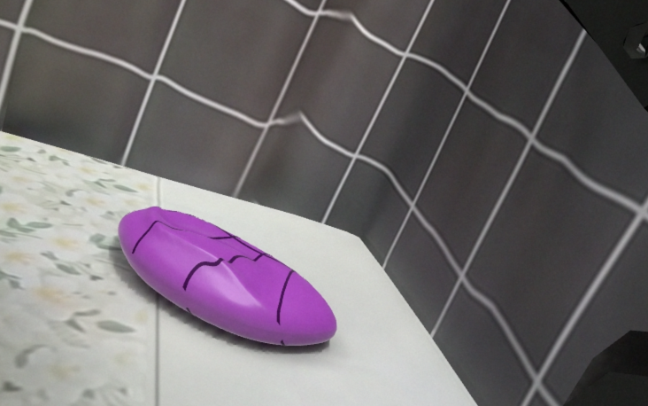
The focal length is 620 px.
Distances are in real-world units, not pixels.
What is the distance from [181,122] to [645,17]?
1.889 feet

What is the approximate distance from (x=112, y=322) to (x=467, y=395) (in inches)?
9.90

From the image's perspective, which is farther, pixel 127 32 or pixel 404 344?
pixel 127 32

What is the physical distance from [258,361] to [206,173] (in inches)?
11.58

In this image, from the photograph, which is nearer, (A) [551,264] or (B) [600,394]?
(B) [600,394]

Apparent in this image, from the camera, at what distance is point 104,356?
32.9 centimetres

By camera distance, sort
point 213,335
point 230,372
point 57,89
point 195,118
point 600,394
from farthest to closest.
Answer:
1. point 195,118
2. point 57,89
3. point 213,335
4. point 230,372
5. point 600,394

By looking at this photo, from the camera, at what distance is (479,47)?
56.3 cm

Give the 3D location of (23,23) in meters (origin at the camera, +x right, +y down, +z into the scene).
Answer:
(-0.261, -0.155, 0.535)

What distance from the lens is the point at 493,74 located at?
535 millimetres

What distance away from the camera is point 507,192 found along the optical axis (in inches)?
18.71

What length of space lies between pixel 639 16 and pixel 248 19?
21.95 inches

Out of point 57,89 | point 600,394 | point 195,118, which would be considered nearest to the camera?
point 600,394

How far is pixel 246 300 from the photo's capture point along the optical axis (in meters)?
0.38

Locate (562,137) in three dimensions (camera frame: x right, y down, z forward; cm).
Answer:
(16.7, -4.6, 43.3)

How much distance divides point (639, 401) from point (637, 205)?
11.98 inches

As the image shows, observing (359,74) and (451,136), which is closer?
(451,136)

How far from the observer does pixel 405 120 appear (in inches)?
25.57

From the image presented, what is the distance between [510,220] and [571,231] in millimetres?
69

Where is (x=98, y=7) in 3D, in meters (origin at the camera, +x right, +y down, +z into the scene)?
(-0.203, -0.176, 0.556)

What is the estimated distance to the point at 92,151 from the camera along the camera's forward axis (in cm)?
61.2

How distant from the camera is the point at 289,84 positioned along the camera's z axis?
0.63 meters

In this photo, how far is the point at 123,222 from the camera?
1.392 ft
